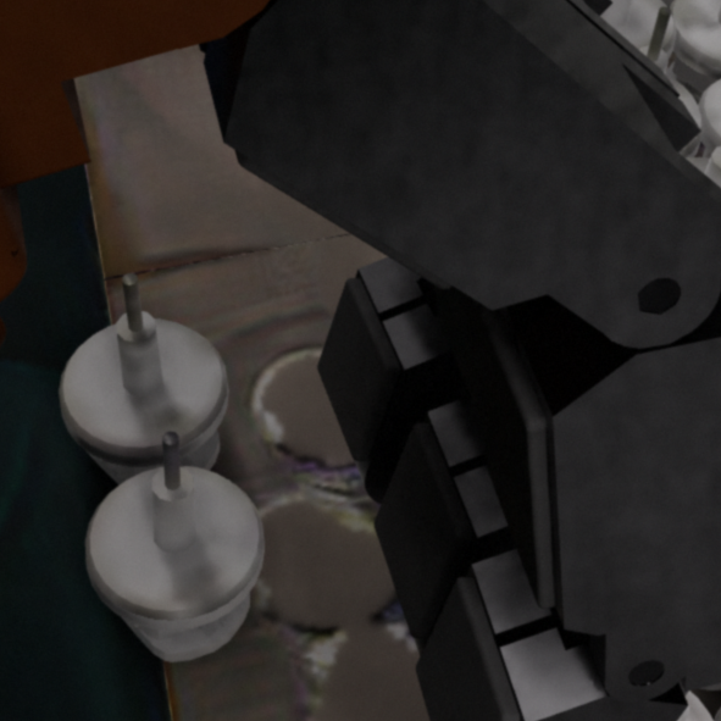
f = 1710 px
Point (382, 199) has a depth from the camera of 16.4 cm.
From the camera's viewpoint, the closer of point (142, 580) and point (699, 597) is point (699, 597).
Between point (636, 176) and point (550, 362), the distance is 3.1 cm.
Measured point to point, point (624, 472) and point (634, 204) are 3.8 cm apart.
As far as I can tell, point (634, 204) is 17.1 cm from the camera.
From point (382, 199) to point (142, 580) it is 20.0 cm.
